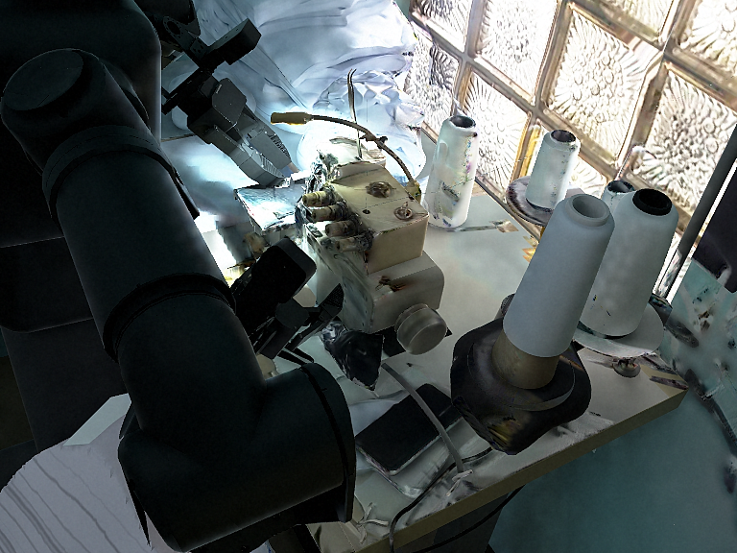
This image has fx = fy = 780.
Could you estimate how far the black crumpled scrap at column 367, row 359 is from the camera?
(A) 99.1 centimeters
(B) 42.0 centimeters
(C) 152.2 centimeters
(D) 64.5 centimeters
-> A
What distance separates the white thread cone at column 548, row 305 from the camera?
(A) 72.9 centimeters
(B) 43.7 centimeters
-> A
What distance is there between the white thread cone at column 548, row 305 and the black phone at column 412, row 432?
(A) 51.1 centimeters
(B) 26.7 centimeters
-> B
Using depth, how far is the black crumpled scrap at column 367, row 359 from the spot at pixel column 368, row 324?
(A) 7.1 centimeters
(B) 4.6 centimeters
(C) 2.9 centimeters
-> B
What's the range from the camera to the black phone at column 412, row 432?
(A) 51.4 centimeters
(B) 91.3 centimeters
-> B
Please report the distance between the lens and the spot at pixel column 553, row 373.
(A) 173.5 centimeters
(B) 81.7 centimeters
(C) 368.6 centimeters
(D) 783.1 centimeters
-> B
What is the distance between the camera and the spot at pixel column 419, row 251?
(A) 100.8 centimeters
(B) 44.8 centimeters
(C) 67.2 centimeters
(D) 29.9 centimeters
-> A
